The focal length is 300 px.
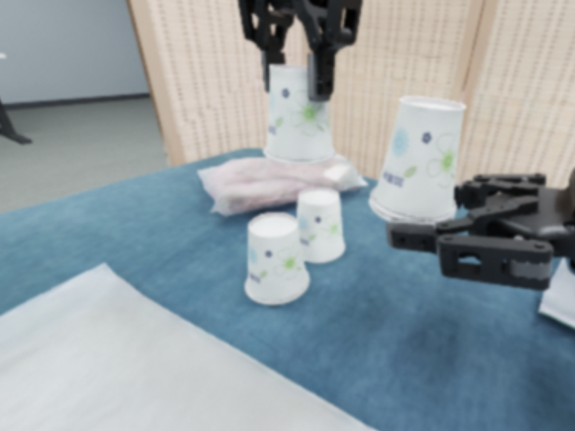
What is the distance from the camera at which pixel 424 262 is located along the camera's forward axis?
1.207 ft

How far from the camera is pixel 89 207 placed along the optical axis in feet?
1.877

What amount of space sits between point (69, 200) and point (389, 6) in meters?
0.833

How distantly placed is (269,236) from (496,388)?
0.251 metres

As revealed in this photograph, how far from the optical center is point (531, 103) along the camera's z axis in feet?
1.935

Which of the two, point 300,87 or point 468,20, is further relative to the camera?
point 468,20

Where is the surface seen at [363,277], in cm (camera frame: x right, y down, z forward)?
(10.4, 7.8, 35.7)

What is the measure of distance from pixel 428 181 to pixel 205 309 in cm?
26.5

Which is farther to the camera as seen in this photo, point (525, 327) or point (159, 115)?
point (159, 115)

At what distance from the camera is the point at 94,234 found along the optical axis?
496 millimetres

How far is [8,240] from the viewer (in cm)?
49.8

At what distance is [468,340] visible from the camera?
0.853ft

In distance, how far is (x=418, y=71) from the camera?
75.2cm

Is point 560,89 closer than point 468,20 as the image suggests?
Yes

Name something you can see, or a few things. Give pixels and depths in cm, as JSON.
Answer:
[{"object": "paper cup", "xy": [271, 262], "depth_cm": 31.8}]

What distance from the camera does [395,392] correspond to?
234mm

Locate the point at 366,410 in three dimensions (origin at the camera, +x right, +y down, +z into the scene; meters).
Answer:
(0.068, 0.155, 0.227)

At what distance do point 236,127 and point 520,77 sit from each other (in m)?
0.745
